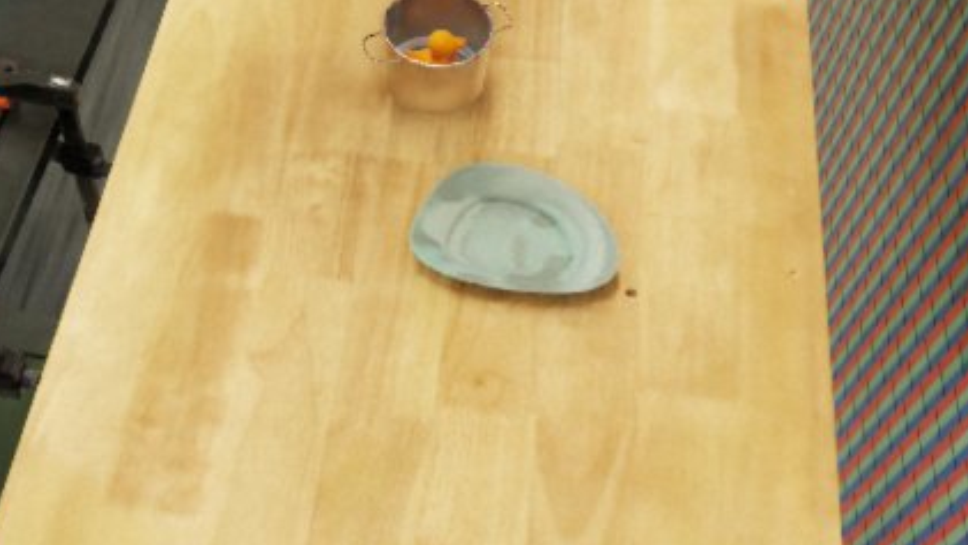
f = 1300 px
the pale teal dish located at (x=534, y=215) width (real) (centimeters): 16
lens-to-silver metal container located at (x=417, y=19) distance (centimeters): 118
